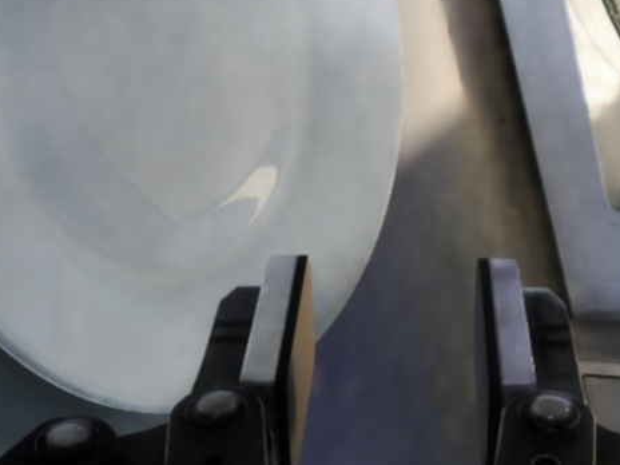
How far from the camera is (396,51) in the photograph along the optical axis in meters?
0.370

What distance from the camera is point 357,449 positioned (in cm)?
38.8

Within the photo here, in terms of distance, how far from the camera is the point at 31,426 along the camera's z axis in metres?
0.282

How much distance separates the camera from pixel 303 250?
345 mm

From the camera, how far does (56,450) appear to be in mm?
141

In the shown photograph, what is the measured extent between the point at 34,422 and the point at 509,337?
158 mm

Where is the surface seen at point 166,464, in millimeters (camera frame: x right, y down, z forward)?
(-17, 28, 137)

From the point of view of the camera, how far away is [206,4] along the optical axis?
321mm

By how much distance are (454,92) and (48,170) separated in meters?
0.203

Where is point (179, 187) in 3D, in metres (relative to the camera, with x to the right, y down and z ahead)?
(-0.035, -0.012, 0.312)

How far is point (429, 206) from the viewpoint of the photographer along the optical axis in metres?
0.423

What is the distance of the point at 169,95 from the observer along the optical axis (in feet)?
1.019

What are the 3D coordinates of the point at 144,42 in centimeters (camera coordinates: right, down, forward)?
(-4.3, -5.0, 30.4)

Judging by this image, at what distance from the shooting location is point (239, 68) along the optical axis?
1.086ft

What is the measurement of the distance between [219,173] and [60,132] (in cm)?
5.6

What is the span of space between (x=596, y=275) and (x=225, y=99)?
21.2 cm
